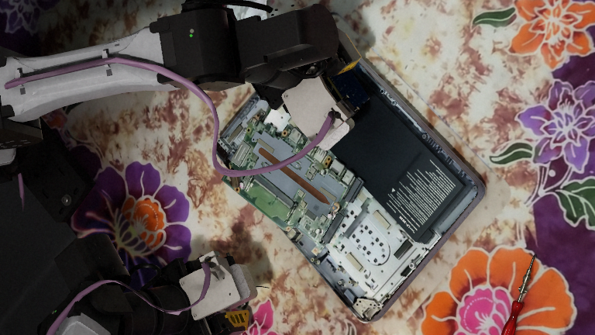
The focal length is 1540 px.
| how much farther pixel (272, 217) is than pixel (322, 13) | 0.24 m |
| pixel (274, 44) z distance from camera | 1.55 m |
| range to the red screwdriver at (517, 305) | 1.67 m |
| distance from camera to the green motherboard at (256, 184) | 1.83 m |
